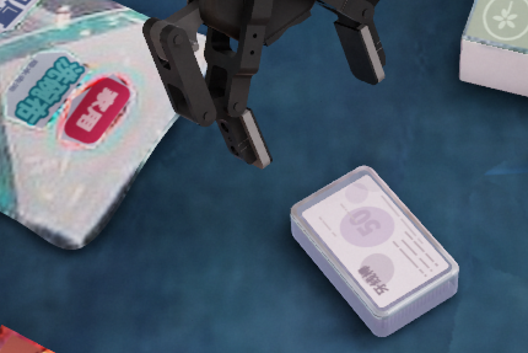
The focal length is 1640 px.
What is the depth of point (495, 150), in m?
0.990
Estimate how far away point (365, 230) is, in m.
0.937
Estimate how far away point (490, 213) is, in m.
0.963
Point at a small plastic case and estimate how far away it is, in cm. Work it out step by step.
Location: (381, 226)
Edge pixels: (323, 187), (426, 312)
Apparent size = √((426 − 323)² + (312 − 187)²) = 162 px
True size ≈ 9.4 cm
Distance from the camera = focal length × true size / apparent size = 1640 × 9.4 / 162 = 95.2 cm
